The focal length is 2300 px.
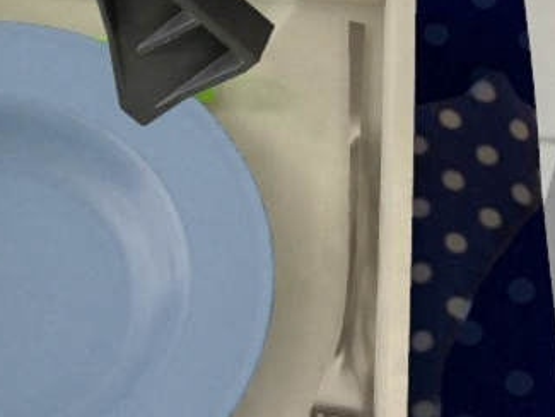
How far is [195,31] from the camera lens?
78.7 centimetres

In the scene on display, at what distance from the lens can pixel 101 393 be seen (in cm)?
102.2

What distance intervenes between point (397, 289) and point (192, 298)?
0.099 m

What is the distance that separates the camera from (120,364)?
102.9 cm

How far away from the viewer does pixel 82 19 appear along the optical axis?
1.122 meters

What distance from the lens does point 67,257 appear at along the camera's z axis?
1.056 m

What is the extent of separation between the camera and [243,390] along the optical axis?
3.261 feet

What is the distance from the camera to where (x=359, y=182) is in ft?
3.560

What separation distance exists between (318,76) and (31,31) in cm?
14.1

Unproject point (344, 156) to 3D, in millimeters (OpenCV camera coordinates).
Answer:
(32, -25, 1091)

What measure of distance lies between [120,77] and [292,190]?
278mm

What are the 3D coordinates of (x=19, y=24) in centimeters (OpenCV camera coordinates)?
(-12.1, -8.6, 107.7)

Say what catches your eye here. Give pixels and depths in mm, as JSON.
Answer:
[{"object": "metal fork", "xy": [333, 392], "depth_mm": 1031}]

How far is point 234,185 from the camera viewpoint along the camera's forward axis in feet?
3.423

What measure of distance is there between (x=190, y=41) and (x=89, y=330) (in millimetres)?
277
